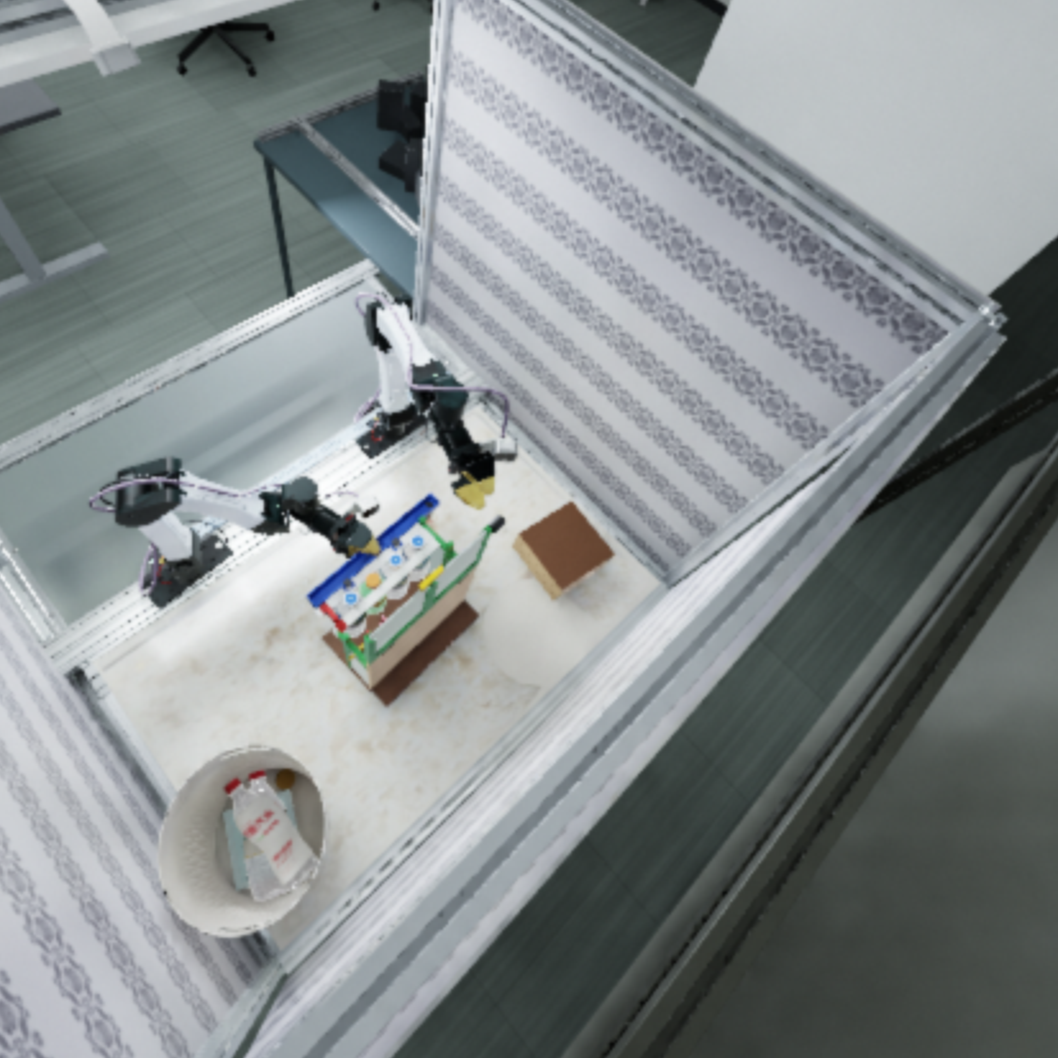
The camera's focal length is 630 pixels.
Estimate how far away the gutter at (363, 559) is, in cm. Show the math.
True size ~ 34.4 cm
Endpoints: (310, 604), (437, 499)
Apparent size = sqrt((437 - 310)**2 + (604 - 499)**2) = 165 px
Distance = focal length * true size / apparent size = 630 * 34.4 / 165 = 131.3 cm
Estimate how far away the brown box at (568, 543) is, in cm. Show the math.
True size ~ 18.8 cm
Endpoints: (533, 570), (594, 525)
Apparent size = sqrt((594 - 533)**2 + (570 - 525)**2) = 76 px
Distance = focal length * true size / apparent size = 630 * 18.8 / 76 = 155.8 cm
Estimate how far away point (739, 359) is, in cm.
112.4
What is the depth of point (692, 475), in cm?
138.8
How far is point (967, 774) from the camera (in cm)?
143.0
